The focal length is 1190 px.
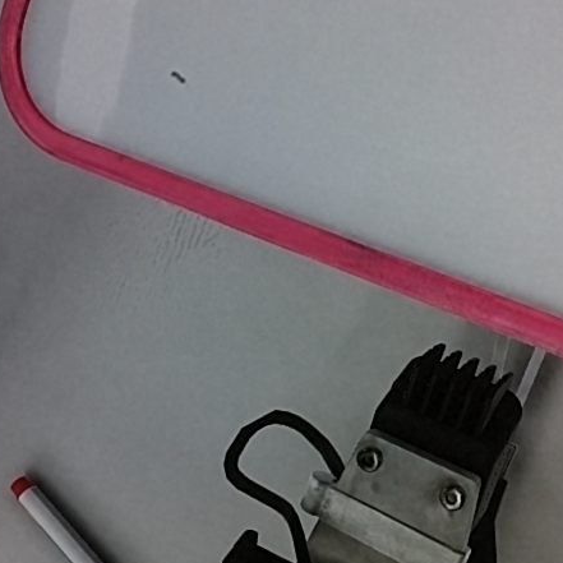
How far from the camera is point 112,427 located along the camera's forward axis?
53.5 centimetres

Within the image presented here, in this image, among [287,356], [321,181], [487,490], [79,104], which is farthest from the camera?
[287,356]

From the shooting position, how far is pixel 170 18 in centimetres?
24.0

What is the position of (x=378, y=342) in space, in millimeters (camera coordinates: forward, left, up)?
(495, -41, -26)

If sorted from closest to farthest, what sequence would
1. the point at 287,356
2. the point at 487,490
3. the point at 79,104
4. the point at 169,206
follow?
the point at 79,104, the point at 487,490, the point at 287,356, the point at 169,206

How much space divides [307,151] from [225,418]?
0.303 metres

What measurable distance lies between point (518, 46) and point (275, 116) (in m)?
0.049

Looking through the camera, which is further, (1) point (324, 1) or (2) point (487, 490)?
(2) point (487, 490)

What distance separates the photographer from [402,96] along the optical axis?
218mm

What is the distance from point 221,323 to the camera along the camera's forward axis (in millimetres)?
523

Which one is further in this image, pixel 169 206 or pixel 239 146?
pixel 169 206

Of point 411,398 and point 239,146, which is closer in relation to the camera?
point 239,146

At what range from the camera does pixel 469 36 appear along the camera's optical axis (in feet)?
0.698

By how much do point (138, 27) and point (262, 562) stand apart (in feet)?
0.609

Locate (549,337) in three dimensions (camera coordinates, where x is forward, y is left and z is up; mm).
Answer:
(203, -46, -10)

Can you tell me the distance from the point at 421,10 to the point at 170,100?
54 mm

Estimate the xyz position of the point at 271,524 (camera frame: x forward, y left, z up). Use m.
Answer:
(0.500, 0.004, -0.103)

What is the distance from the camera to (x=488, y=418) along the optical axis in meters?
0.322

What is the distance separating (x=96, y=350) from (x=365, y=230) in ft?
1.121

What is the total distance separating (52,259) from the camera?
0.560 m

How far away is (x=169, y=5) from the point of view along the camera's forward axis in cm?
24.0

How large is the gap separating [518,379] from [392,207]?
0.269m

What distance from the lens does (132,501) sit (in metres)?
0.526
